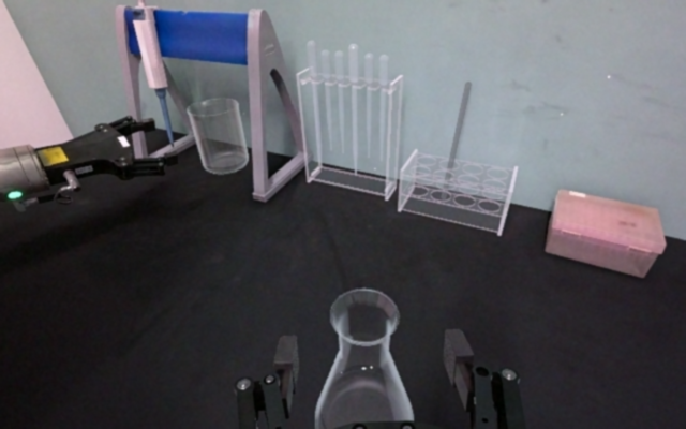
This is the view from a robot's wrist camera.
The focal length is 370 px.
**How far is the spot at (210, 247) from where the picture was taken?
A. 53.6 cm B. 27.2 cm**
A

**How far does the low test tube rack at pixel (457, 201) lie from the point of view of this shot?
A. 59.9 cm B. 41.6 cm C. 28.9 cm**
A

**Estimate the real-world distance between the erlenmeyer flask at pixel (366, 364) and the spot at (144, 284).
A. 35.7 cm B. 24.7 cm C. 51.7 cm**
A

**Tell me the distance from the camera to the clear glass beaker at pixel (224, 142).
A. 66.7 cm B. 34.0 cm**
A

**Report the point-to-point distance between the clear glass beaker at pixel (224, 142) and the tall clear rack at pixel (392, 137).
A. 30.6 cm B. 20.1 cm**
A

**What's the distance to the pink pipette tip box at pixel (617, 232) from the camera position?
A. 44.9 cm B. 141.8 cm C. 79.8 cm**
A

**Distance of the spot at (25, 189) from the lens?
A. 43.1 cm B. 83.8 cm C. 317.7 cm D. 163.2 cm**
A

**How far is the erlenmeyer flask at pixel (366, 364) from me, looking through this camera?
A. 7.1 cm B. 13.3 cm C. 24.8 cm**
C

